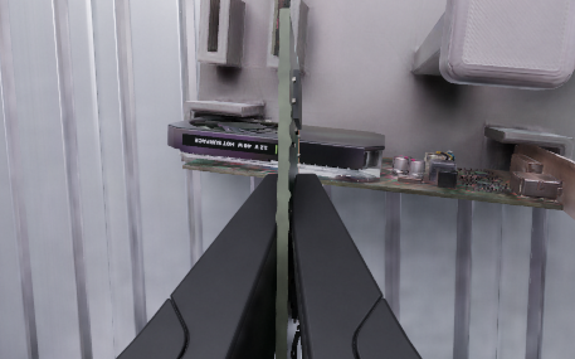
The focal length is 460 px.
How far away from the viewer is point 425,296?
0.264 metres

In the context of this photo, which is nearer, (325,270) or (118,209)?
(325,270)

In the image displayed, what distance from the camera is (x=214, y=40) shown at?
0.791 ft

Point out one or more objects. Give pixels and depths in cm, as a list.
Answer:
- gpu (573, 188): 15.5 cm

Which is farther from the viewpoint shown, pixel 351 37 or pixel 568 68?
pixel 351 37

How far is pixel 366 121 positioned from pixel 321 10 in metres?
0.064

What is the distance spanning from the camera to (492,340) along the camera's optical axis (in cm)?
26.0

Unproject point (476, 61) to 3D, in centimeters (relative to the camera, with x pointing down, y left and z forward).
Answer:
(-2.7, -4.4, 10.1)

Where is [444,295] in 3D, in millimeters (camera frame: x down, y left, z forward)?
(67, -91, 261)

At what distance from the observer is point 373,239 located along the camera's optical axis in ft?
0.869

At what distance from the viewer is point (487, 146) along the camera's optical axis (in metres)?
0.235

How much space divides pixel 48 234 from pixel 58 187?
33 mm

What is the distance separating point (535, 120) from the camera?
227mm

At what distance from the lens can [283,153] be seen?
7.3cm

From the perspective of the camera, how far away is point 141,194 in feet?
0.959

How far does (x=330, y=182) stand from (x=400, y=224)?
0.328 ft

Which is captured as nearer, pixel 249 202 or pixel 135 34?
pixel 249 202

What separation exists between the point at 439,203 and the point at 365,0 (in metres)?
0.118
